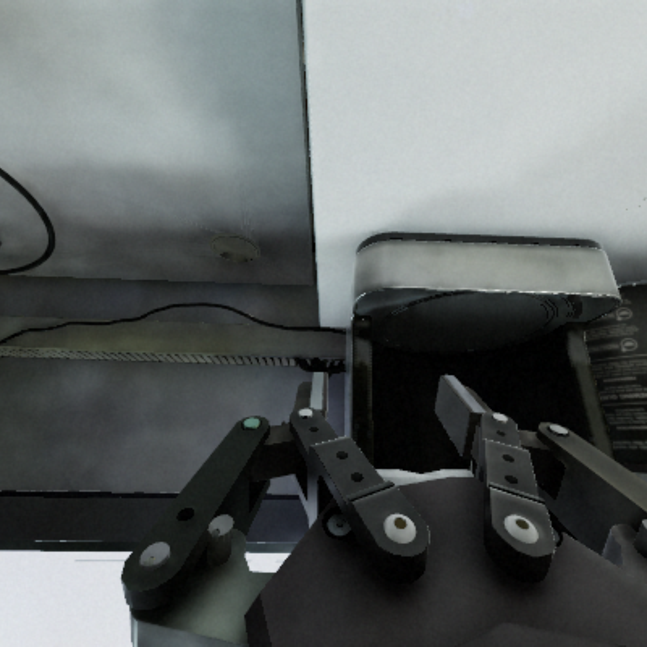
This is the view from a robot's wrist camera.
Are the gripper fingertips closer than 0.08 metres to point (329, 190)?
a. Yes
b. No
b

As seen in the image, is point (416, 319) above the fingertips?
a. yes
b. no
a

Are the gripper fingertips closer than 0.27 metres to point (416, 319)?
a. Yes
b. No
a

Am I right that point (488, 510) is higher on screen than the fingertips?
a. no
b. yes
a

